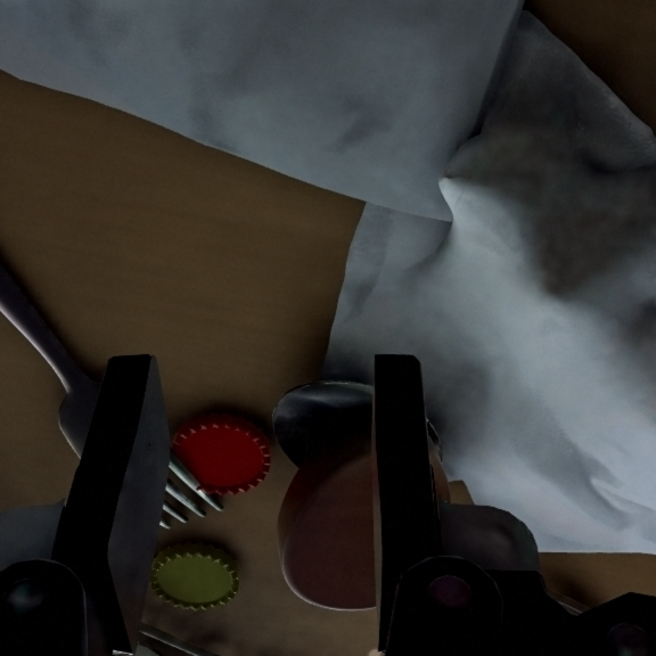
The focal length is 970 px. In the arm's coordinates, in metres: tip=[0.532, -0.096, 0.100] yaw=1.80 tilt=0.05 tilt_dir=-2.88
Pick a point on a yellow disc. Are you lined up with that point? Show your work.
Yellow disc: at (196, 585)
Going straight down, the gripper lands at: (295, 102)
Gap right in the image: about -0.041 m
Gap up in the image: about -0.193 m
Image right, in the arm's axes = (cos(yaw), sin(yaw)) = (cos(1.80), sin(1.80)) = (-0.227, 0.974)
Image up, in the arm's axes = (-sin(yaw), cos(yaw)) = (-0.974, -0.227)
Move = gap right * image right + gap up * image up = -0.041 * (-0.227, 0.974) + (-0.193) * (-0.974, -0.227) = (0.197, 0.004) m
Goal = tip + move = (0.532, -0.096) + (0.197, 0.004) = (0.729, -0.092) m
Distance to move = sqrt(0.197^2 + 0.004^2) = 0.197 m
Lined up (within 0.02 m)? 0.197 >= 0.02, so no
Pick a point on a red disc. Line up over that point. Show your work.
Red disc: at (235, 448)
Going straight down, the gripper lands at: (295, 102)
Gap right in the image: about -0.022 m
Gap up in the image: about -0.122 m
Image right, in the arm's axes = (cos(yaw), sin(yaw)) = (cos(1.80), sin(1.80)) = (-0.227, 0.974)
Image up, in the arm's axes = (-sin(yaw), cos(yaw)) = (-0.974, -0.227)
Move = gap right * image right + gap up * image up = -0.022 * (-0.227, 0.974) + (-0.122) * (-0.974, -0.227) = (0.124, 0.006) m
Goal = tip + move = (0.532, -0.096) + (0.124, 0.006) = (0.656, -0.090) m
Distance to move = sqrt(0.124^2 + 0.006^2) = 0.124 m
Already lined up (within 0.02 m)? 0.124 >= 0.02, so no
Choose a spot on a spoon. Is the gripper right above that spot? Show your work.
Spoon: at (326, 398)
Going straight down, the gripper lands at: (295, 102)
Gap right in the image: about 0.007 m
Gap up in the image: about -0.096 m
Image right, in the arm's axes = (cos(yaw), sin(yaw)) = (cos(1.80), sin(1.80)) = (-0.227, 0.974)
Image up, in the arm's axes = (-sin(yaw), cos(yaw)) = (-0.974, -0.227)
Move = gap right * image right + gap up * image up = 0.007 * (-0.227, 0.974) + (-0.096) * (-0.974, -0.227) = (0.092, 0.029) m
Goal = tip + move = (0.532, -0.096) + (0.092, 0.029) = (0.624, -0.067) m
Distance to move = sqrt(0.092^2 + 0.029^2) = 0.096 m
Lined up (within 0.02 m)? 0.096 >= 0.02, so no
